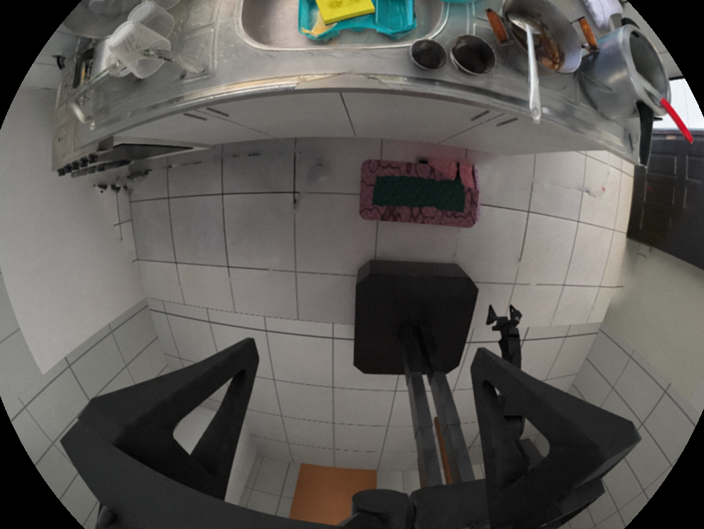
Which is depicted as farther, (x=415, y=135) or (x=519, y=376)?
(x=415, y=135)

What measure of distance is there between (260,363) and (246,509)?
193.0cm

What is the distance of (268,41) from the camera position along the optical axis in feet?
1.383

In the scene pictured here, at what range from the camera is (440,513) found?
32.1 cm

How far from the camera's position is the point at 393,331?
127.3 cm

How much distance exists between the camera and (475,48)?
325mm

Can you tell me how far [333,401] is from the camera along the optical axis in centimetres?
178.5

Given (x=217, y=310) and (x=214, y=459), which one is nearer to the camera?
(x=214, y=459)

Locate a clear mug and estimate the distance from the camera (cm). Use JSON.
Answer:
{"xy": [143, 66], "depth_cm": 25.0}

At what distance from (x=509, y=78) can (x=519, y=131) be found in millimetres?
310

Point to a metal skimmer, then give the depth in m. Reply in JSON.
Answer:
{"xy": [536, 113], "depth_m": 0.262}

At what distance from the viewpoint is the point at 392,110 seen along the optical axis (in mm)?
611

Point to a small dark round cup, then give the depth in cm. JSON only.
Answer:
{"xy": [426, 59], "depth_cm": 34.4}

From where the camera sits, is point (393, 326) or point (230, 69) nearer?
point (230, 69)

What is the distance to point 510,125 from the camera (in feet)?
1.775

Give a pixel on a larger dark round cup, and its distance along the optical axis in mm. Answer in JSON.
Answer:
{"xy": [463, 50], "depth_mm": 329}

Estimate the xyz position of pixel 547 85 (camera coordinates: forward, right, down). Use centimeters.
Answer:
(32.7, 39.0, -35.7)

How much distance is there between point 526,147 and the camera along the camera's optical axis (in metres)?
0.769

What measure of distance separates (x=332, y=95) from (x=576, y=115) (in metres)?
0.549

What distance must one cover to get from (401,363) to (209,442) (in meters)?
1.385

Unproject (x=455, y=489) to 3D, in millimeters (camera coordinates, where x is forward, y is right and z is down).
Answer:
(371, 214, 469)
